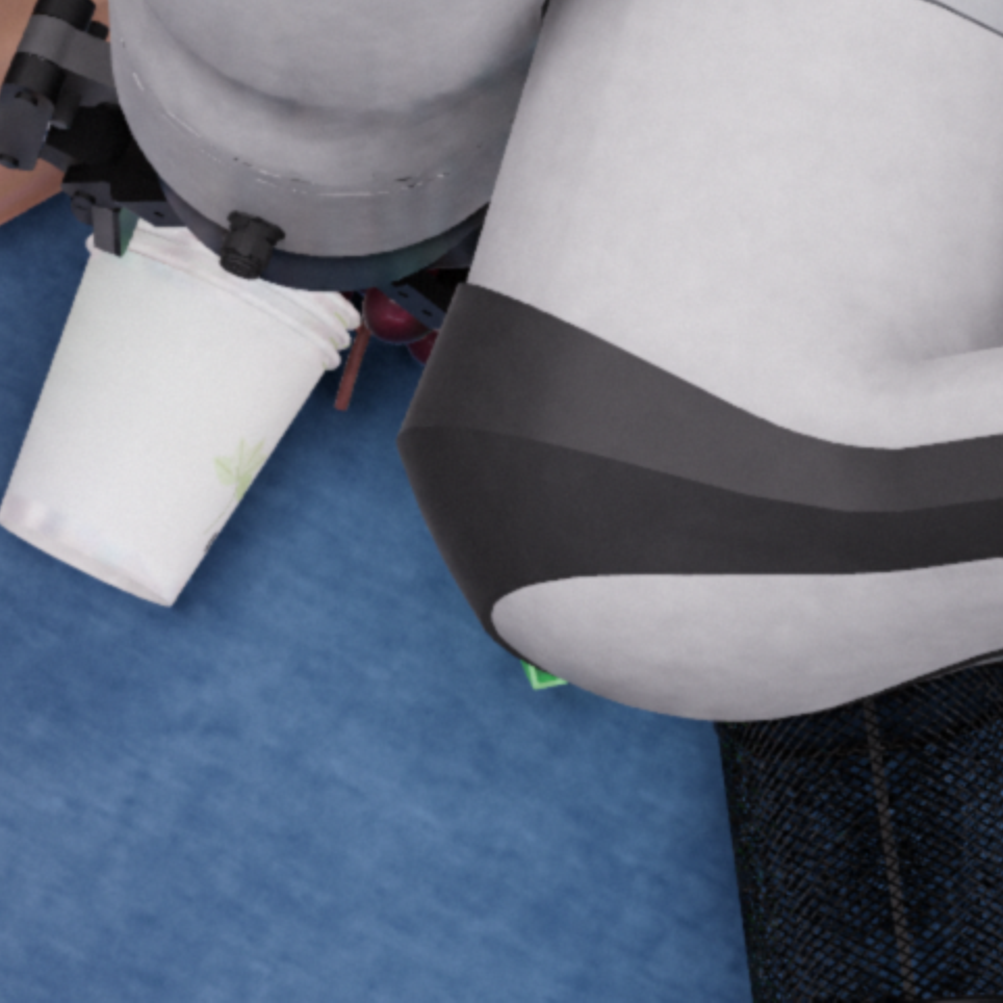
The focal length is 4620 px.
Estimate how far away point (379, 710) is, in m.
1.255
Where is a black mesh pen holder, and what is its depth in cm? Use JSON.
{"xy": [860, 723], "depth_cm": 122.6}
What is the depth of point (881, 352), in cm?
73.3
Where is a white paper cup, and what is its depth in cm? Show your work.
Location: (152, 442)
Endpoints: (49, 372), (255, 475)
Span in the image = sqrt((255 - 49)^2 + (475 - 372)^2) = 230 px
Physical span: about 6.2 cm
Depth = focal length * physical span / span in the image = 4620 * 6.2 / 230 = 124.5 cm
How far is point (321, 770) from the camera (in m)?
1.249
